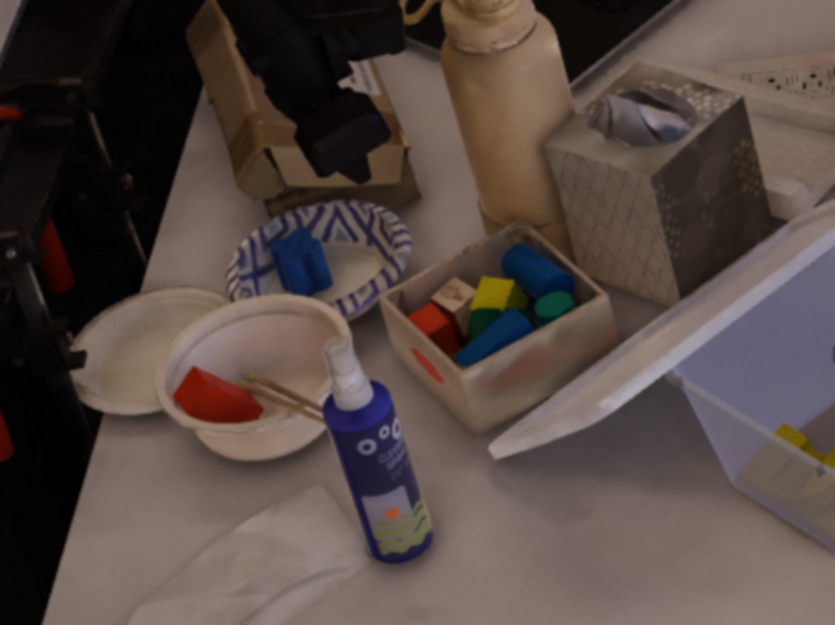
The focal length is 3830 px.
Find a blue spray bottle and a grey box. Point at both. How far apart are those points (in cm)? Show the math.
Blue spray bottle: at (381, 459), depth ≈ 271.1 cm
Grey box: at (654, 133), depth ≈ 296.2 cm
Gap across the image ≈ 32.6 cm
Depth gap = 296.2 − 271.1 = 25.1 cm
Distance = √(gap across the image² + depth gap²) = √(32.6² + 25.1²) = 41.1 cm
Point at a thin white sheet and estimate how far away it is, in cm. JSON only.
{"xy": [309, 559], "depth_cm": 279.8}
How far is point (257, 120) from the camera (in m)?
3.089
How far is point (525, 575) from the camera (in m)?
2.731
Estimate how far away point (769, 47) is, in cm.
314.6
